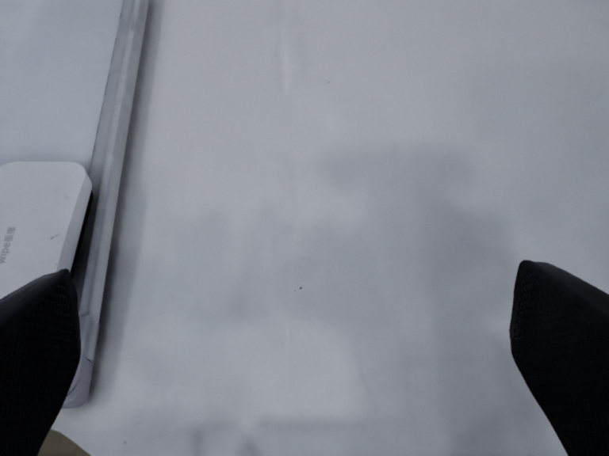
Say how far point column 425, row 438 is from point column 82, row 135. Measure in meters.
0.30 m
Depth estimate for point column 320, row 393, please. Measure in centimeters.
29 cm
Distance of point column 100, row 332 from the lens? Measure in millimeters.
303 mm
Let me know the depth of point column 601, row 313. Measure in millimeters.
89 mm
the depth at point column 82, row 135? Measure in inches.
14 in
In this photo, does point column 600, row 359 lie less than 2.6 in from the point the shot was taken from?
no
